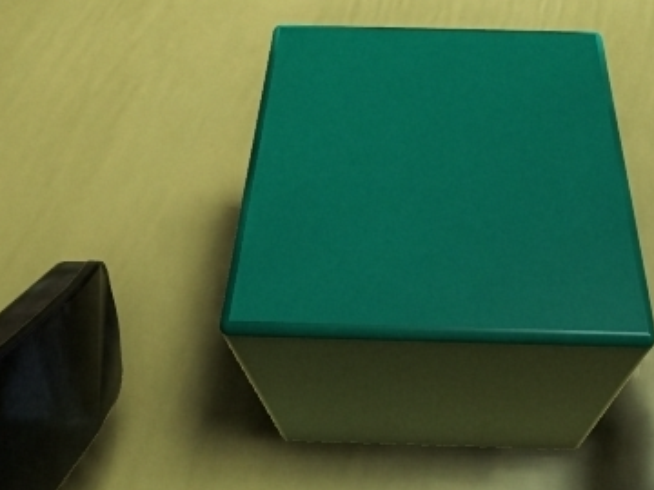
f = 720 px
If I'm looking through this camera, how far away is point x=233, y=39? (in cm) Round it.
18 cm
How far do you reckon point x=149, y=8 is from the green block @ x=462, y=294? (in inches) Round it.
5 in
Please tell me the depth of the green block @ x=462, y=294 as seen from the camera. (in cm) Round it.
8 cm
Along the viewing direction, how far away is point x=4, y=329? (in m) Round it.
0.09 m
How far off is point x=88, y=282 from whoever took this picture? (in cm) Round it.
10 cm
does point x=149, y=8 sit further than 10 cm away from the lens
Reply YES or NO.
YES
